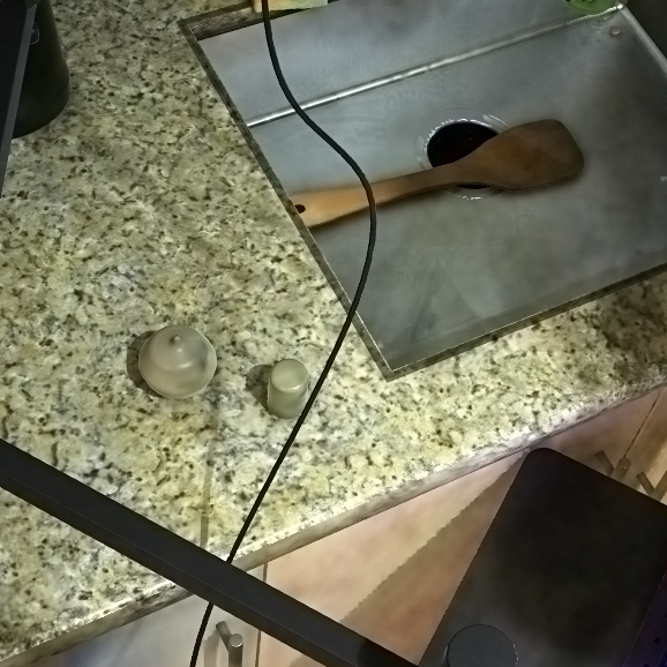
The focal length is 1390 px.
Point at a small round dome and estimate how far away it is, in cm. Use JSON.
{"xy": [165, 359], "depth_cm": 102.7}
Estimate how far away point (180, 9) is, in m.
1.252
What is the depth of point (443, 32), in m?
1.435
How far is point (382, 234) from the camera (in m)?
1.363
